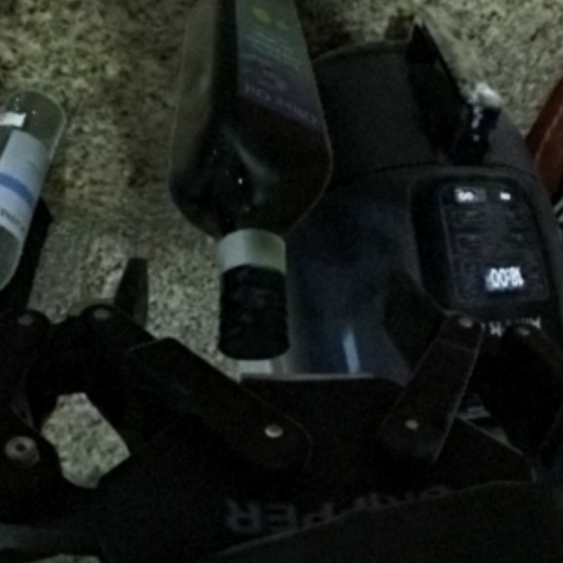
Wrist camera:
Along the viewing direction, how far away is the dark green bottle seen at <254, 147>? 20.3 cm.
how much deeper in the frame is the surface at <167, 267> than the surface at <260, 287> 37.5 cm.
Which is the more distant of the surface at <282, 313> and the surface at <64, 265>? The surface at <64, 265>.
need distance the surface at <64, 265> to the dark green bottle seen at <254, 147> 45.2 cm.
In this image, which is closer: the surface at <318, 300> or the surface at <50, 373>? The surface at <50, 373>.
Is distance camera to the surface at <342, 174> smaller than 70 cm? Yes.
